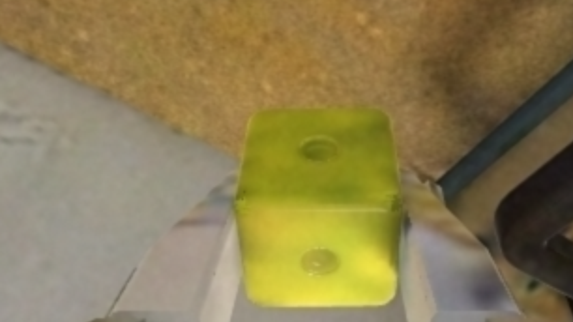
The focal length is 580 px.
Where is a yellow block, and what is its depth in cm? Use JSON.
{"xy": [291, 240], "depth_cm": 12.4}
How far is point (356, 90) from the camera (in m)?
0.419
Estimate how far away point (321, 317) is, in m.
0.399
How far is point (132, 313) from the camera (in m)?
0.088
